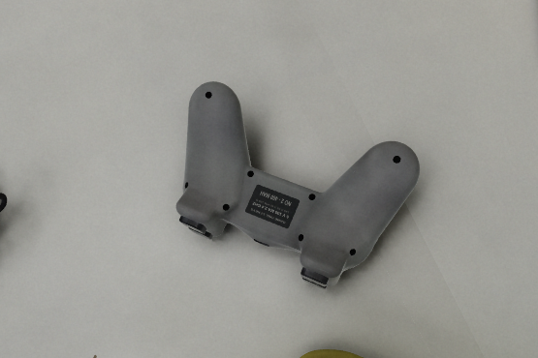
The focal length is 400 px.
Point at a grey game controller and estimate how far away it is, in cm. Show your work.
Pixel: (388, 173)
Edges: (185, 157), (387, 224)
Apparent span = √((387 − 185)² + (224 − 157)²) = 213 px
Physical span ≈ 13.0 cm
Depth = focal length × physical span / apparent span = 400 × 13.0 / 213 = 24.4 cm
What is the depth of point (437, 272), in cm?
25.2
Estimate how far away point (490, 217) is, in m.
0.256
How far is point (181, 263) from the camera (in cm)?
27.5
